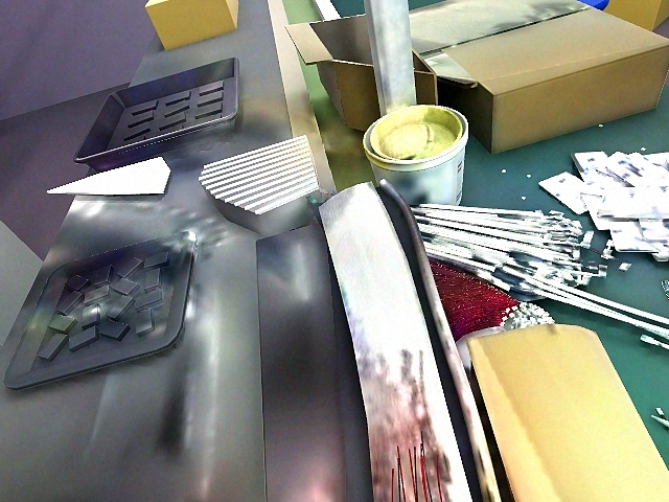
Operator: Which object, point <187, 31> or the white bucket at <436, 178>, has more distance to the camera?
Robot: Point <187, 31>.
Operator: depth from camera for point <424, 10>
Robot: Roughly 82.5cm.
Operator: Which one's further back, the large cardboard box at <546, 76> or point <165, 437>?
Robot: The large cardboard box at <546, 76>.
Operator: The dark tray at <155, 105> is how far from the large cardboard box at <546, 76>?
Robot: Roughly 85.6cm.
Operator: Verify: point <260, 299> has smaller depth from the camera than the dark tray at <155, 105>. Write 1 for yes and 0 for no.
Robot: 1
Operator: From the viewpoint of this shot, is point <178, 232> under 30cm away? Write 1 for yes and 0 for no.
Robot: 0
